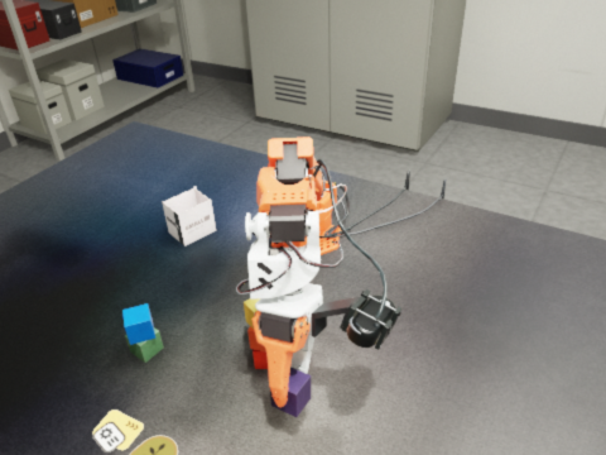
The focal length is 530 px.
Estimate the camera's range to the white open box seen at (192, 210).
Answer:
777 millimetres
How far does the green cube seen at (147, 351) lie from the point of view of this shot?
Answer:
612 millimetres
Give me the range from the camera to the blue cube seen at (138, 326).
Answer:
589 millimetres
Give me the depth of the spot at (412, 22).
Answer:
2159 millimetres
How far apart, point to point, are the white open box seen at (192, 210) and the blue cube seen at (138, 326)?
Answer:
233 millimetres
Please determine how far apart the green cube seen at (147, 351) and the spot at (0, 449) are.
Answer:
172 millimetres
